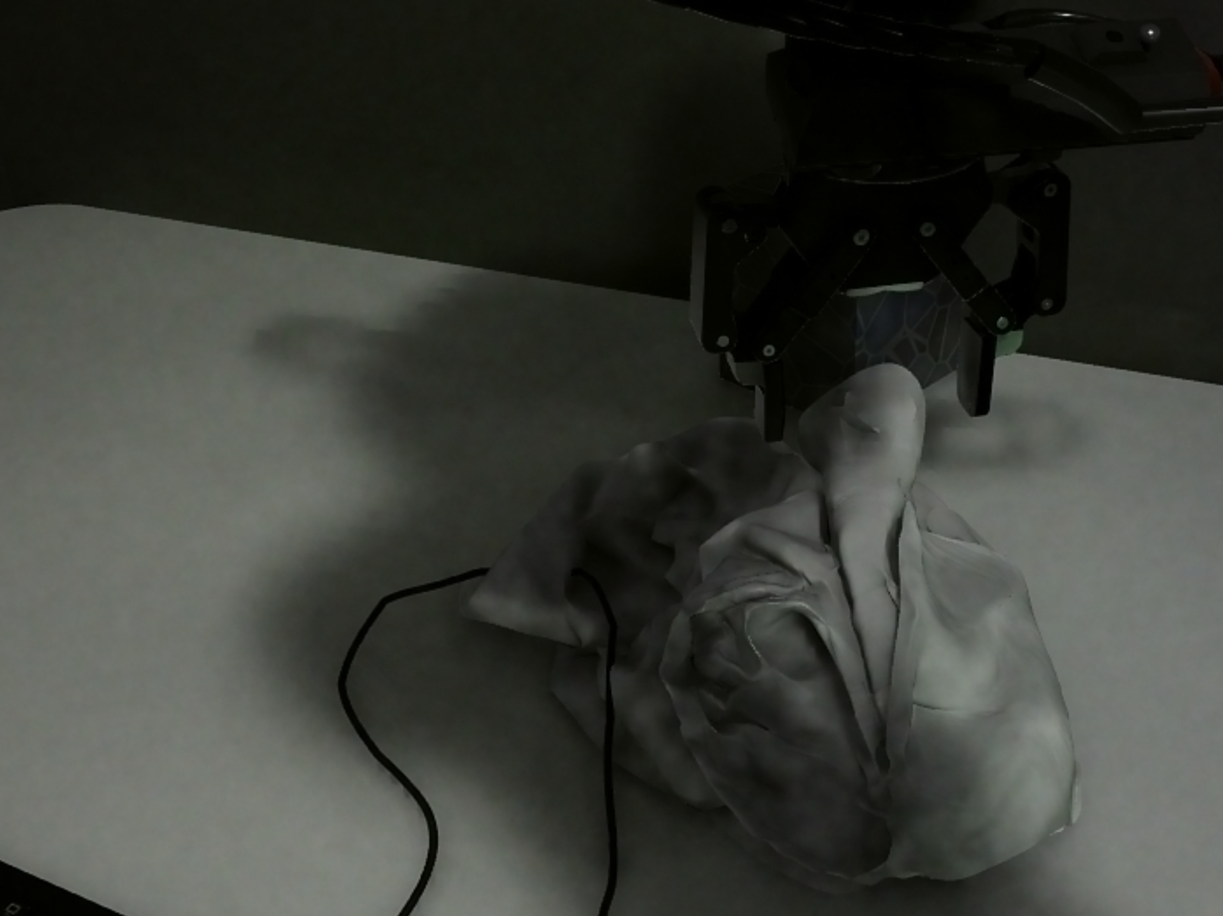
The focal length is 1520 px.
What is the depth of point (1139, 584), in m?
0.755
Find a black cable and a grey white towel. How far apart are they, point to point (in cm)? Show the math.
Black cable: pixel (614, 848), depth: about 61.2 cm
Grey white towel: pixel (908, 739), depth: about 56.8 cm
Difference across the image: about 12.1 cm
Depth difference = 61.2 - 56.8 = 4.4 cm
Total distance = sqrt(difference across the image^2 + depth difference^2) = sqrt(12.1^2 + 4.4^2) = 12.9 cm
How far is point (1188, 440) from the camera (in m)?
0.867
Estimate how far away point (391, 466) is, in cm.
88.2
